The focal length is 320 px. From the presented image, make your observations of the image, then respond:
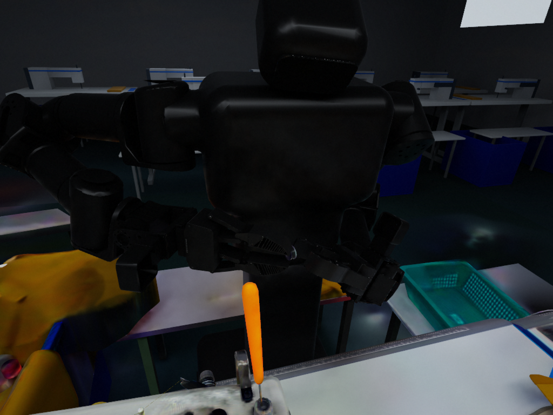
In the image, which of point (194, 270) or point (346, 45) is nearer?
point (346, 45)

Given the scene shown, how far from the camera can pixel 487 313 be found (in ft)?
3.492

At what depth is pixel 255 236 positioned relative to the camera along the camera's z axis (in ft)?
1.474

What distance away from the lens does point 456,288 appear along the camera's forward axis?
118.9 cm

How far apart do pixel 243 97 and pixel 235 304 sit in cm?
80.6

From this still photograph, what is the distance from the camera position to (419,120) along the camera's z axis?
1.951 ft

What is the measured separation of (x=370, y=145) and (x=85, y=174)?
472 millimetres

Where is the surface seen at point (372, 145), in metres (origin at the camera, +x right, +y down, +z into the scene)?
(0.169, -0.110, 0.559)

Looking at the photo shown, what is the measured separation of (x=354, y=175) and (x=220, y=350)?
2.953ft

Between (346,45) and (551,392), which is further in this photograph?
(551,392)

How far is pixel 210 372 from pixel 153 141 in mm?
353

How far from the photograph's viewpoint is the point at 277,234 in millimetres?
462

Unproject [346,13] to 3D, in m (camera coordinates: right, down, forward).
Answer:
(0.092, -0.255, 0.419)

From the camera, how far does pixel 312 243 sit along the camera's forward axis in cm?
53.9

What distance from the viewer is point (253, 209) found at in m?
0.569

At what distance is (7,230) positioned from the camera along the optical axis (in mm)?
1129

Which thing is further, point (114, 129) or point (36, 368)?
point (36, 368)
